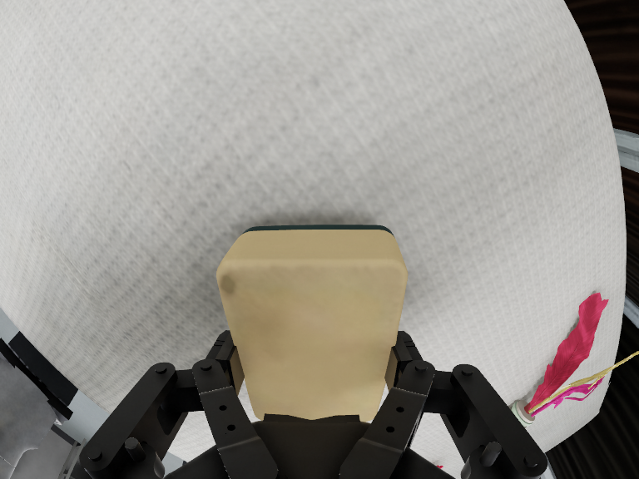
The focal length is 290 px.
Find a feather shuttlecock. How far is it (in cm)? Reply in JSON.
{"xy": [577, 348], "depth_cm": 20.1}
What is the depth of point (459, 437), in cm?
8.3
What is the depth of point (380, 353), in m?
0.12
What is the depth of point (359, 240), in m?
0.12
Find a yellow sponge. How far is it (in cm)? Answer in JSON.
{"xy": [295, 358], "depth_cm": 12.3}
